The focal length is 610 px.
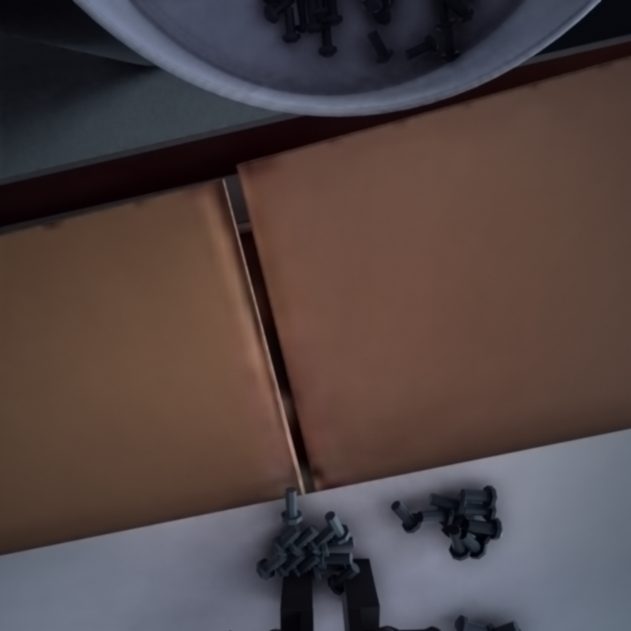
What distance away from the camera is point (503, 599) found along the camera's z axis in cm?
17.2

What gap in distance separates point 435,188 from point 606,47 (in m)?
0.203

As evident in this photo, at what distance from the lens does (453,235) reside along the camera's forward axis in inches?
5.56

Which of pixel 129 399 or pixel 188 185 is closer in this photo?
pixel 129 399

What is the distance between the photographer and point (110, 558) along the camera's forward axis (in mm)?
165

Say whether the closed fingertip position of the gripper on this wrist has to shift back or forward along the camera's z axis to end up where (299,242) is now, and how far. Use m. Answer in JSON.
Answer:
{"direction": "back", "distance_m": 0.031}

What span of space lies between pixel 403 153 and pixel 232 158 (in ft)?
0.568

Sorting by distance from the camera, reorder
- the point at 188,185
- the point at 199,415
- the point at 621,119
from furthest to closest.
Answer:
the point at 188,185 → the point at 199,415 → the point at 621,119

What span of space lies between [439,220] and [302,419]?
0.059 metres

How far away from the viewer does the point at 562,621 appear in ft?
0.575

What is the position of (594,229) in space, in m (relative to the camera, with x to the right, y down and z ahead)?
(0.064, -0.020, 0.141)

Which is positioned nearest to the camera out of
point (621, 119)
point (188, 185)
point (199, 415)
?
point (621, 119)

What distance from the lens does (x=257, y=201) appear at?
13.8 centimetres

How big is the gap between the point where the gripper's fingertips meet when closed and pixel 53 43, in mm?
343

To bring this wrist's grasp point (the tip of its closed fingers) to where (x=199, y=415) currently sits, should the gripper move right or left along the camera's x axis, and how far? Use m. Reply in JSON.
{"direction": "left", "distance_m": 0.032}

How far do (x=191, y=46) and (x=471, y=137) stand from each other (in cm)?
9.0

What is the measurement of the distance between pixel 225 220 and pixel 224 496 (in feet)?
0.241

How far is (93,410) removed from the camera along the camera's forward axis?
153 millimetres

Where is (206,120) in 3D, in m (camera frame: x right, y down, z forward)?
(-0.110, -0.198, 0.621)

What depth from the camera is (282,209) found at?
0.454 feet

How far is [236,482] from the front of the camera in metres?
0.161

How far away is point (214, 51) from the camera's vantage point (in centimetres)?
17.7

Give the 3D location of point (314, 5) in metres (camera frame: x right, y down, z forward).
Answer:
(0.000, -0.087, 0.172)

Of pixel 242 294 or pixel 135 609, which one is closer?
pixel 242 294

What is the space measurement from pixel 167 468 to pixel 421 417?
0.219 feet

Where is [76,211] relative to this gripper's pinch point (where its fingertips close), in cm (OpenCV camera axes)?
(-11.7, -12.2, 12.0)

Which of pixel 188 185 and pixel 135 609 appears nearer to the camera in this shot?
pixel 135 609
